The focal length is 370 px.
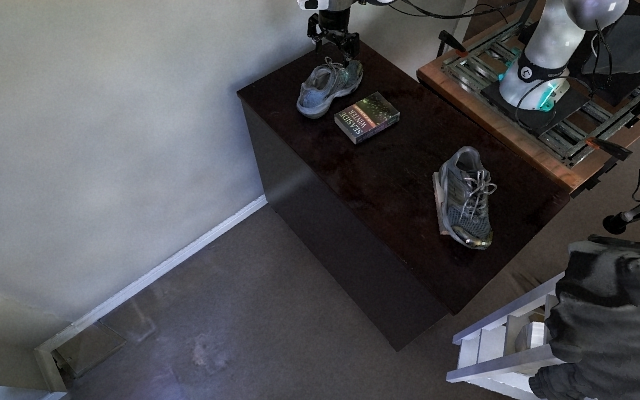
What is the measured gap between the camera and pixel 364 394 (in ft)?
4.712

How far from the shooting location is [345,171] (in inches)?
40.41

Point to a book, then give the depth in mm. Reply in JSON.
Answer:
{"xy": [374, 119], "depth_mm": 1084}

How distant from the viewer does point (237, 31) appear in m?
1.100

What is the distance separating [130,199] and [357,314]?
3.309 ft

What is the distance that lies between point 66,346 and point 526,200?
1807 mm

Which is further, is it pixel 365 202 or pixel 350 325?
pixel 350 325

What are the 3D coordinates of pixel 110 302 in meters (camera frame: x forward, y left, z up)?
(1.566, 0.892, -0.437)

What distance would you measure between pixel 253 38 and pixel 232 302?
1.084 meters

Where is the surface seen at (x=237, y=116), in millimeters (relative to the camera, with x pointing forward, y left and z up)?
(1339, 300, 304)

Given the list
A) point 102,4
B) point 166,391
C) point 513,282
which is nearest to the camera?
point 102,4

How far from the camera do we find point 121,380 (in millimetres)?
1474

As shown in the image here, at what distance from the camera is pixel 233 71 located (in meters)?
1.190

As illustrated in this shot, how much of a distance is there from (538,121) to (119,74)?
116.3 cm

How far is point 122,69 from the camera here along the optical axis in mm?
949

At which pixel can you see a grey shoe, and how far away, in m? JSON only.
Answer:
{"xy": [317, 91], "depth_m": 1.050}

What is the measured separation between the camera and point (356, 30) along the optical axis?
1.457 meters

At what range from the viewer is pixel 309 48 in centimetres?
135.0
